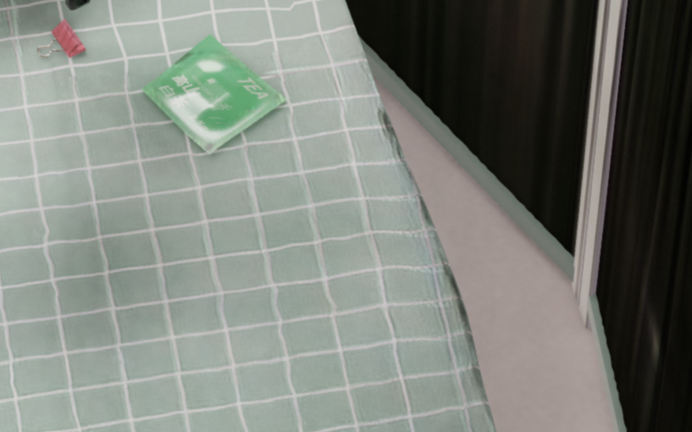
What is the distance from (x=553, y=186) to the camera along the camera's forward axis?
393.1cm

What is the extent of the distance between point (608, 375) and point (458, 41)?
411 millimetres

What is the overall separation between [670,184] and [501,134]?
604 mm

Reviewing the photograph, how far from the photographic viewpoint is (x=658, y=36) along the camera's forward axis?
3357 mm

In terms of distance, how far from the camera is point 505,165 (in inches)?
157.95

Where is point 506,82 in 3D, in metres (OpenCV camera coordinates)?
(0.178, -0.147, 3.889)

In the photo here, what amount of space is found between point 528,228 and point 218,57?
833 millimetres

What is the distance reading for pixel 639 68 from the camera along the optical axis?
347.3cm

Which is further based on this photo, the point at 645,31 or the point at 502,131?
the point at 502,131

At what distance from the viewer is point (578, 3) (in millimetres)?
3645

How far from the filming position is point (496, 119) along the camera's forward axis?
3.97 metres

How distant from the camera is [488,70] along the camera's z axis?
3.92 metres

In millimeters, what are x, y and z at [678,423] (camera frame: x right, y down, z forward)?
(332, 206, 3510)

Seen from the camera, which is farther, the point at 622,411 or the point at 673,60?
the point at 622,411

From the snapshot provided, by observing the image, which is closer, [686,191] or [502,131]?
[686,191]

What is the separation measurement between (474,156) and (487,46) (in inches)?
8.69

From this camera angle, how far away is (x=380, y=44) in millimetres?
4130
